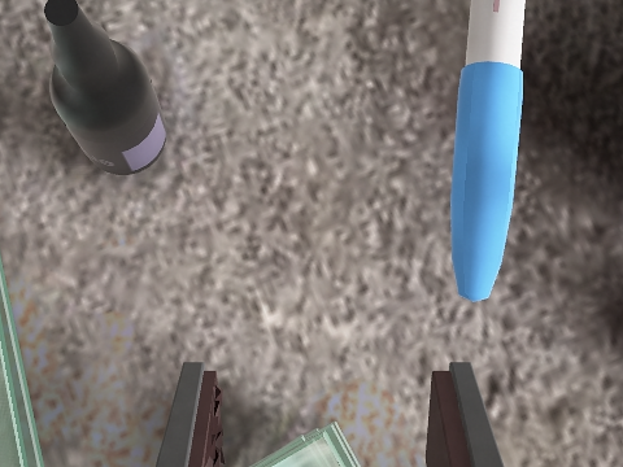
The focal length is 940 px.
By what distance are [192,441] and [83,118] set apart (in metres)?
0.12

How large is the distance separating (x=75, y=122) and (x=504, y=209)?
10.9 centimetres

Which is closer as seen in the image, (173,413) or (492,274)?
(173,413)

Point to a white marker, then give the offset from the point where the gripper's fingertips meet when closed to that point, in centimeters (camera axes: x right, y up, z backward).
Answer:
(492, 23), offset (3.4, 7.3, -3.5)

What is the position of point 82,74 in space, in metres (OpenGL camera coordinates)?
(-0.051, 0.036, -0.210)

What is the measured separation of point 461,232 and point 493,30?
0.04 meters

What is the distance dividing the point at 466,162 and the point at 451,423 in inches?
2.51

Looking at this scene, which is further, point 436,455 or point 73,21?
point 73,21

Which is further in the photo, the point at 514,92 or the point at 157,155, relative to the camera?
the point at 157,155

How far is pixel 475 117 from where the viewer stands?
18.8 cm

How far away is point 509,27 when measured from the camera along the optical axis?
19.2 centimetres

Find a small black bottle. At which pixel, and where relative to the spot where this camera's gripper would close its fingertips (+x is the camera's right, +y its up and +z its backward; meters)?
(116, 110), offset (-0.050, 0.060, -0.072)

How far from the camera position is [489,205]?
0.18m

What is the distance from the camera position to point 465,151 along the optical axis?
0.19 meters

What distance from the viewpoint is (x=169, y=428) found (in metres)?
0.14

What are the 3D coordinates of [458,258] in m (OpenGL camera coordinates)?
(0.029, -0.005, -0.185)

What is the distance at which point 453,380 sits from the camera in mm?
149

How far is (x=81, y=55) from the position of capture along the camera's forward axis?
0.20 metres

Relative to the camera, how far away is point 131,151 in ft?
0.84
